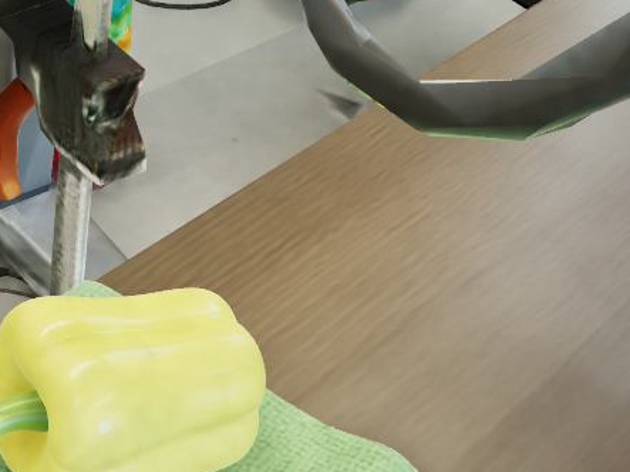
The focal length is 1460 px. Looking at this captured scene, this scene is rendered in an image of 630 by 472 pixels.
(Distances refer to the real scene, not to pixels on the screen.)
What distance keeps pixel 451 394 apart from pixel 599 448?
0.041m

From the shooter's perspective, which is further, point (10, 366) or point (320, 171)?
point (320, 171)

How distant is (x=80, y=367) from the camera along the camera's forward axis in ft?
0.990

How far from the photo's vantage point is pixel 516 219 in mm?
452

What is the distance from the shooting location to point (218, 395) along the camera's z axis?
321 mm

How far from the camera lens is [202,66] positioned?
1709 millimetres

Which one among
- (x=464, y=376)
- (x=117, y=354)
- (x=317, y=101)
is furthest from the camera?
(x=317, y=101)

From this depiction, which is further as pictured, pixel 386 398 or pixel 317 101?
pixel 317 101

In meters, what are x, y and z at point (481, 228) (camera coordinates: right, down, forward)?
(0.051, -0.002, 0.445)

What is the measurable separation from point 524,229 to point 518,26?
120mm

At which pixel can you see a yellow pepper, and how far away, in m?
[107, 364], 0.304 m

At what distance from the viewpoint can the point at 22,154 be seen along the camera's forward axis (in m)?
1.359

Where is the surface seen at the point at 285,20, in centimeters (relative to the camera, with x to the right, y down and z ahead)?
(-3.7, -26.9, 181.7)

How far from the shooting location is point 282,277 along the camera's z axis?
0.410 meters

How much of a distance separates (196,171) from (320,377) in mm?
1188

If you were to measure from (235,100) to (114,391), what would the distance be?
138.2 cm

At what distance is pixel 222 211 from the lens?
0.428m

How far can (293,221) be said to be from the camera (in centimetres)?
43.0
